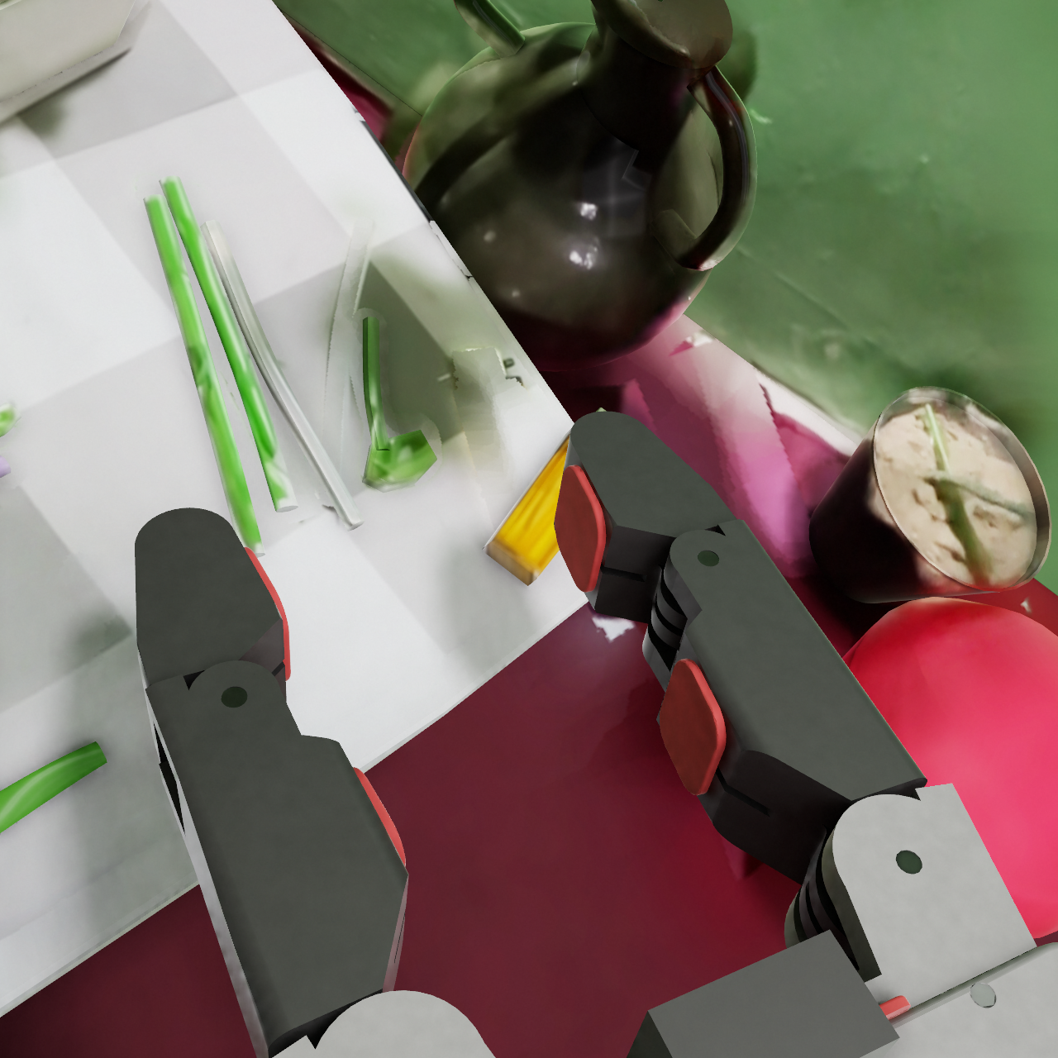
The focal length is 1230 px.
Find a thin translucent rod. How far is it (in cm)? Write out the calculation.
Position in the image: (307, 434)
Edge pixels: (203, 223), (353, 529)
Size in pixels = sqrt((353 - 203)**2 + (529 - 223)**2) = 341 px
Physical size ~ 12.6 cm
Distance from the camera = focal length * physical size / size in pixels = 1230 * 12.6 / 341 = 45.4 cm
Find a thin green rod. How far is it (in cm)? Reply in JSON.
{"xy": [253, 407], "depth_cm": 42.4}
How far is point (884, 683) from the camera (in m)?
0.648
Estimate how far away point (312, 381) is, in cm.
44.4
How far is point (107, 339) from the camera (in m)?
0.417
